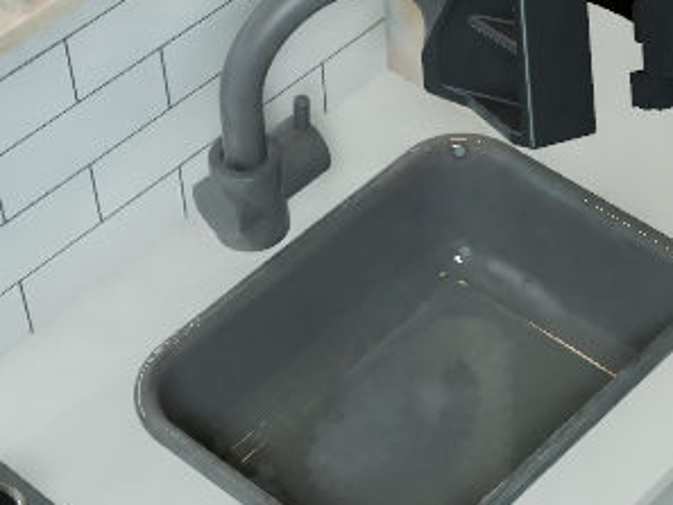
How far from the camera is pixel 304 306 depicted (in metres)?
1.025

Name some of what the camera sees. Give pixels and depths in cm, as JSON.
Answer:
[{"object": "tap spout", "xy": [241, 139], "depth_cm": 97.5}, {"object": "tap lever", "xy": [302, 105], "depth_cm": 100.1}]

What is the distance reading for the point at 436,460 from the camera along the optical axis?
1.000 m

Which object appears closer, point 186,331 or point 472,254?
point 186,331

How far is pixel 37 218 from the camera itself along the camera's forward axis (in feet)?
3.131

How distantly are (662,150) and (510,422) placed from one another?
15.8cm

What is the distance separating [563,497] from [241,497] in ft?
0.452

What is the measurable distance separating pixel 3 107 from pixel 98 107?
57mm

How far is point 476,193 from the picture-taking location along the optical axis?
3.487ft

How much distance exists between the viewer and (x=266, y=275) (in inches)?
39.43

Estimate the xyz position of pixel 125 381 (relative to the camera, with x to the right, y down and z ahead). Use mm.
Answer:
(-95, 58, 968)

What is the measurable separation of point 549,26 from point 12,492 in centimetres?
43.1

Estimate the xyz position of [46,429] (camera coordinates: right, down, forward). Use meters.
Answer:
(-0.129, 0.079, 0.952)

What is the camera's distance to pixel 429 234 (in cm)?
107.3

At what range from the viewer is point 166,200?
101.8 centimetres

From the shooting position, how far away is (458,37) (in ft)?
1.851
